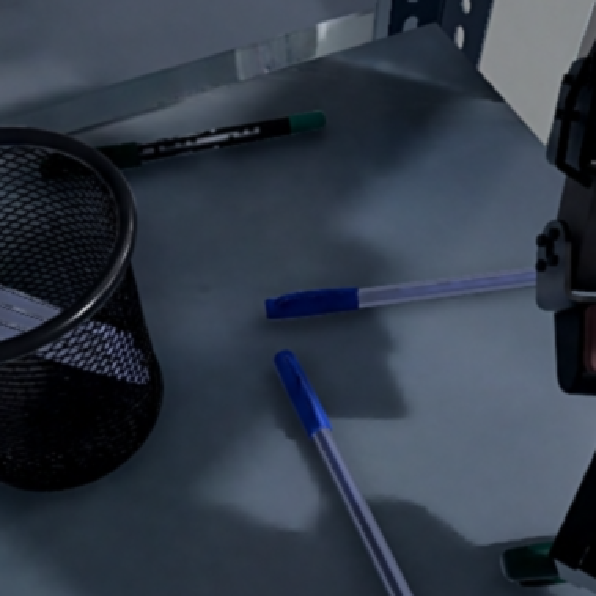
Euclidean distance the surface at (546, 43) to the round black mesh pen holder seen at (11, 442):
31 cm
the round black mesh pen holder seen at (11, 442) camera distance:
26 cm
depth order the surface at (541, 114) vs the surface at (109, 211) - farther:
The surface at (541, 114)
